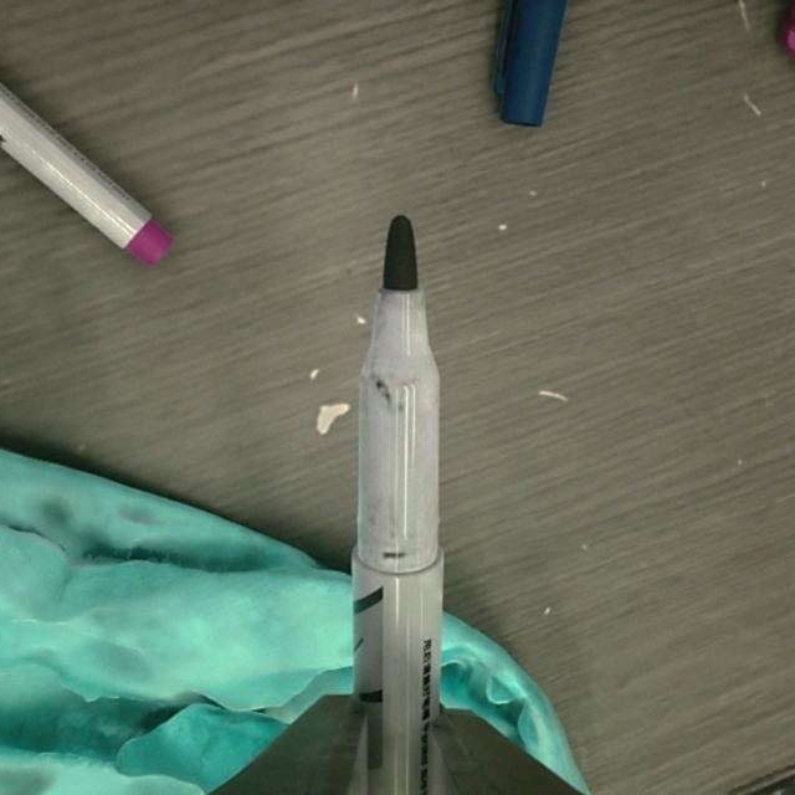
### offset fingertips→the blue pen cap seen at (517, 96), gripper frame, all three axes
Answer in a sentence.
Seen from the gripper's frame, the fingertips reach the blue pen cap seen at (517, 96) by moving 3.1 cm to the right, 4.5 cm up and 13.5 cm forward.

